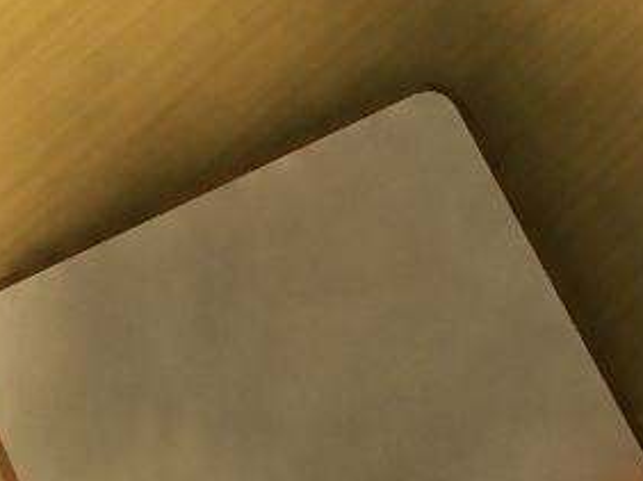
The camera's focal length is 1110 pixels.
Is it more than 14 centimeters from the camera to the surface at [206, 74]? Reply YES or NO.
YES
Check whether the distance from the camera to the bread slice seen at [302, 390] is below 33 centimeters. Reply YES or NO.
YES
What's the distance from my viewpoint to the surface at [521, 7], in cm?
It's roughly 21.9 centimeters from the lens.
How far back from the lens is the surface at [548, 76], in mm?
215 millimeters, roughly.
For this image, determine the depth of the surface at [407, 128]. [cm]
The depth is 19.1 centimeters.
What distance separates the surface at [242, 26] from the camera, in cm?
Looks like 21.8 centimeters.
